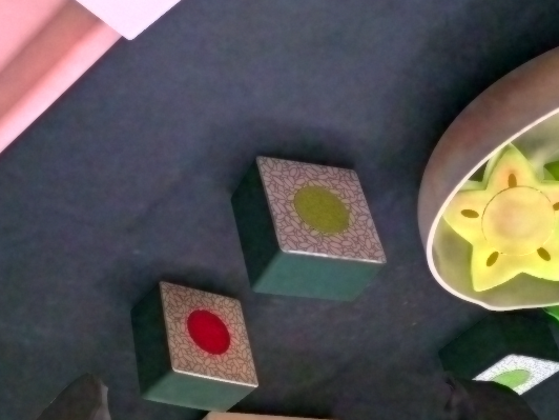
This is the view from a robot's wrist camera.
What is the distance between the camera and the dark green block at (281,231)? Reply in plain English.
10.3 inches or so.

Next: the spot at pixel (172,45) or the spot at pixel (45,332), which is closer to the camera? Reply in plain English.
Pretty sure it's the spot at pixel (172,45).

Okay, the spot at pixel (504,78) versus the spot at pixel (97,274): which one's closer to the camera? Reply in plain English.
Closer: the spot at pixel (504,78)

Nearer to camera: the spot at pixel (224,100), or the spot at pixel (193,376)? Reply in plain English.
It looks like the spot at pixel (224,100) is nearer.

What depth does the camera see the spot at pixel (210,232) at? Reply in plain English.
Roughly 12.1 inches.

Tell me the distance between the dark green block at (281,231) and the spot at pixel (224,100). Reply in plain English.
roughly 1.6 inches

